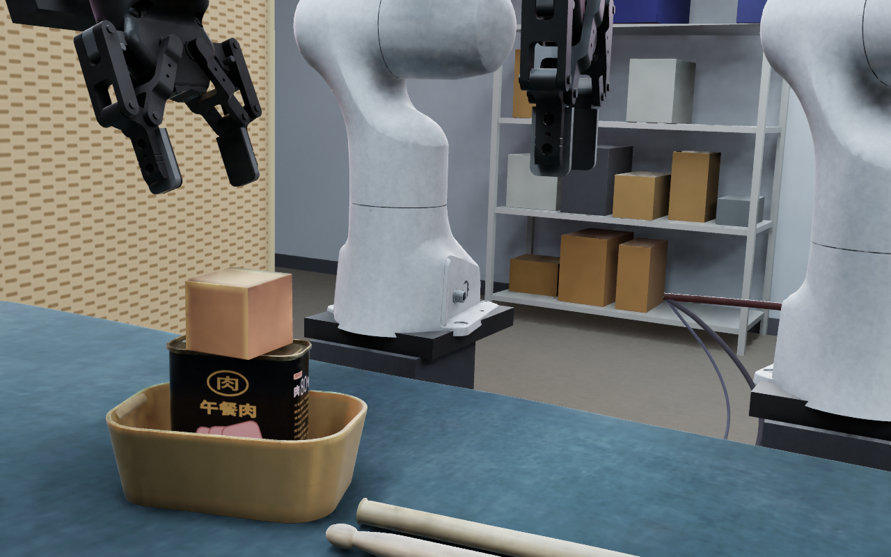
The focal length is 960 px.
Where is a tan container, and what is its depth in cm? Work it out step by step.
Pixel: (262, 466)
Opposite edges: (112, 446), (355, 459)
Apparent span = √((355 − 112)² + (459 − 446)²) = 243 px
Actual span ≈ 15.7 cm
Distance from the camera = focal length × actual span ÷ apparent span = 960 × 15.7 ÷ 243 = 62.0 cm
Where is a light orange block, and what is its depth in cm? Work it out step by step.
Pixel: (216, 302)
Opposite edges: (185, 313), (292, 312)
Apparent span = √((292 − 185)² + (313 − 312)²) = 107 px
Actual span ≈ 7.1 cm
Distance from the camera = focal length × actual span ÷ apparent span = 960 × 7.1 ÷ 107 = 63.7 cm
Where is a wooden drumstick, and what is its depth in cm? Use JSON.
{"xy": [378, 510], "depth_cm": 60.0}
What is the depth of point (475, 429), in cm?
79.7
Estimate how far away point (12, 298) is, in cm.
139.1
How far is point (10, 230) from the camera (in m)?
1.377
